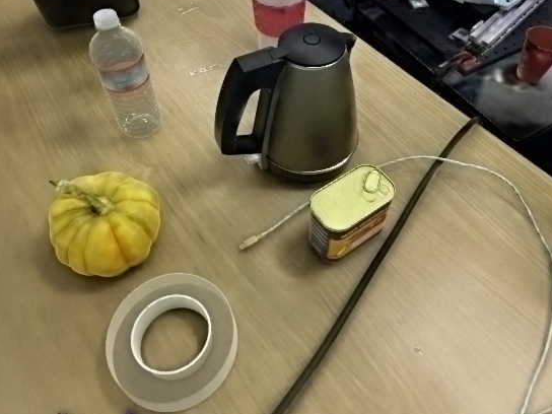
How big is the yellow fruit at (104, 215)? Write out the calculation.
Physical size ≈ 12.2 cm
Opposite edges: (104, 172), (104, 276)
Size in the image = 276 − 172 = 104 px
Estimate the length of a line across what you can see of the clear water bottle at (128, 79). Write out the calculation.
Physical size ≈ 6.3 cm
Opposite edges: (102, 87), (150, 73)
Size in the image = √((150 − 102)² + (87 − 73)²) = 50 px
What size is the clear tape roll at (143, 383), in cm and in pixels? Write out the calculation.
Physical size ≈ 13.5 cm
Opposite edges: (126, 296), (218, 387)
Size in the image = √((218 − 126)² + (387 − 296)²) = 129 px
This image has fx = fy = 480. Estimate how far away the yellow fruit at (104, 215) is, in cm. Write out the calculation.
Distance = focal length × physical size ÷ size in the image = 480 × 12.2 ÷ 104 = 56.3 cm
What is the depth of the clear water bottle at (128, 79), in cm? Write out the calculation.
Distance = focal length × physical size ÷ size in the image = 480 × 6.3 ÷ 50 = 60.5 cm
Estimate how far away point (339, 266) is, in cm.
56.7
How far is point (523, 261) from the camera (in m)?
0.57
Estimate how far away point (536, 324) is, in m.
0.52
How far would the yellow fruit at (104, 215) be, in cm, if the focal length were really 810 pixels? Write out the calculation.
Distance = focal length × physical size ÷ size in the image = 810 × 12.2 ÷ 104 = 95.0 cm
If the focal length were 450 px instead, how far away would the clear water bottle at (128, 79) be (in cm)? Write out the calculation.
Distance = focal length × physical size ÷ size in the image = 450 × 6.3 ÷ 50 = 56.7 cm
